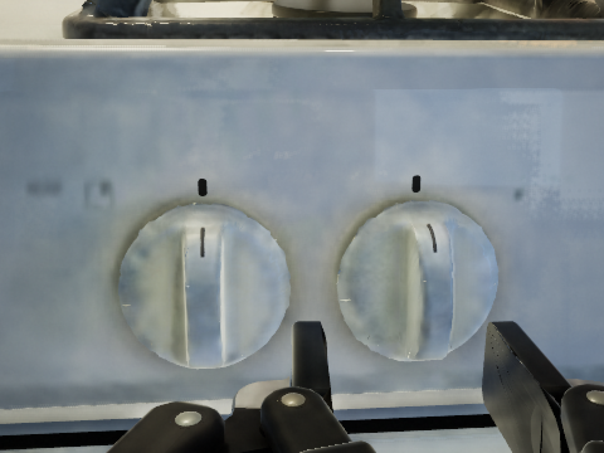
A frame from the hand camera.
For the stove knob at (419, 278) and point (598, 447), which is farther from the camera?
Answer:
stove knob at (419, 278)
Camera-to-point (9, 285) range in cm? Digits only.
Answer:
23.1
camera to point (209, 191) distance pls
Use cm. Digits only.
Answer:
23.2
Which one is more in the foreground, point (4, 136) or point (566, 320)?
Answer:
point (4, 136)
What's the as-the-crow-flies distance from point (4, 136) to the stove knob at (419, 278) in cm? Digits only.
Answer:
14.1
What's the distance from my viewpoint to point (417, 72) in cm? Digits only.
Answer:
23.0
Distance of point (278, 349) from the lens in cm? Digits only.
Answer:
24.7
